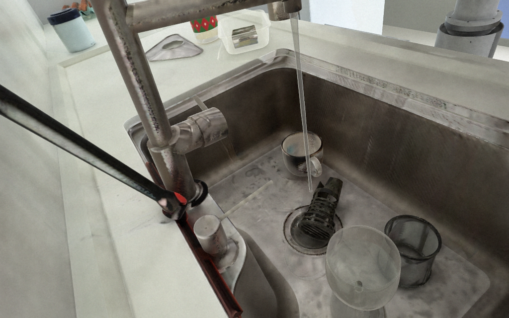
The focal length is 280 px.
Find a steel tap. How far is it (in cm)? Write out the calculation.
Position in the image: (189, 135)
Edge pixels: (172, 134), (221, 111)
Apparent size = √((221 − 172)² + (134 − 111)²) = 54 px
Actual size ≈ 7.4 cm
Distance from the camera = focal length × actual size ÷ apparent size = 280 × 7.4 ÷ 54 = 38.4 cm
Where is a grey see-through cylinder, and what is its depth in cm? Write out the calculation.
Position in the image: (398, 229)
Edge pixels: (407, 214), (425, 283)
Apparent size = √((425 − 407)² + (283 − 214)²) = 71 px
Actual size ≈ 11.1 cm
Distance from the camera = focal length × actual size ÷ apparent size = 280 × 11.1 ÷ 71 = 43.8 cm
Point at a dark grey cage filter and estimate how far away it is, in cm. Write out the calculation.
Position in the image: (336, 187)
Edge pixels: (311, 237), (340, 179)
Apparent size = √((340 − 311)² + (237 − 179)²) = 65 px
Actual size ≈ 13.1 cm
Distance from the camera = focal length × actual size ÷ apparent size = 280 × 13.1 ÷ 65 = 56.4 cm
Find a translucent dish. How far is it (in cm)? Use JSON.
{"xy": [223, 24], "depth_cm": 79.0}
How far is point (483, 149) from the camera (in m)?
0.388
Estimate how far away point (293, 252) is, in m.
0.529
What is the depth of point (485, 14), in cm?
77.5
